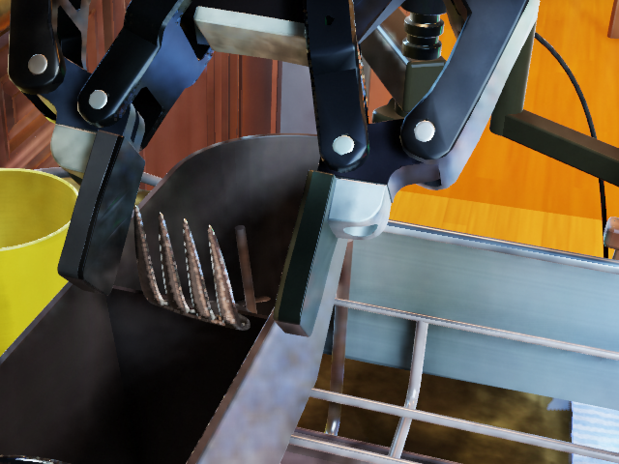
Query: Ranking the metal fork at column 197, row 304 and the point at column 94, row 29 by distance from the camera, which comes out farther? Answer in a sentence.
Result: The point at column 94, row 29, it's more distant.
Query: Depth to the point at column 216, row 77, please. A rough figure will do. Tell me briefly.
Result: Close to 173 cm.
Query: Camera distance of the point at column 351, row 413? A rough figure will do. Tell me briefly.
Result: 49 cm.
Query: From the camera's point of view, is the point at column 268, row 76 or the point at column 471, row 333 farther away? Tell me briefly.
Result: The point at column 268, row 76, I'd say.
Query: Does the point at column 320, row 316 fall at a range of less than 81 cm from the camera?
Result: yep
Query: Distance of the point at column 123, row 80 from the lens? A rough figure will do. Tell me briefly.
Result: Close to 26 cm.
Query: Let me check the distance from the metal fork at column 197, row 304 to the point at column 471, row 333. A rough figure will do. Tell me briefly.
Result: Roughly 17 cm in a straight line.
